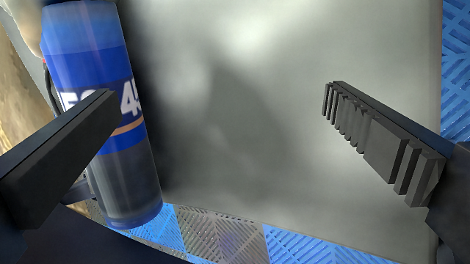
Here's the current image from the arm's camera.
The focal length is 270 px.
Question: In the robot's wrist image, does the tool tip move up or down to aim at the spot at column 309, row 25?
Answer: Up

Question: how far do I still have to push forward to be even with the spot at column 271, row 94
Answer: 2.8 inches

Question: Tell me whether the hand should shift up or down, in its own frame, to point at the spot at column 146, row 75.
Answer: Down

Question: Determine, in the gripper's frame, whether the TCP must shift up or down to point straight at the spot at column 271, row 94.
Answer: Down

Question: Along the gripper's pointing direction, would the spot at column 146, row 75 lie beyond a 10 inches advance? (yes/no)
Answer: No

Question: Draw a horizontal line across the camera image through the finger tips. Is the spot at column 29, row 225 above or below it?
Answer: Below

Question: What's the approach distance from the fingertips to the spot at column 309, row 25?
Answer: 2.0 inches

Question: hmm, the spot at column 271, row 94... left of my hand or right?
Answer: Right

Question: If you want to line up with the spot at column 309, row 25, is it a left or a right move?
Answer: Right

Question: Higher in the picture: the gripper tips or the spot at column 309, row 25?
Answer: The spot at column 309, row 25

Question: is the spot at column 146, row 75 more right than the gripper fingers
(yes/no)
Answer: No

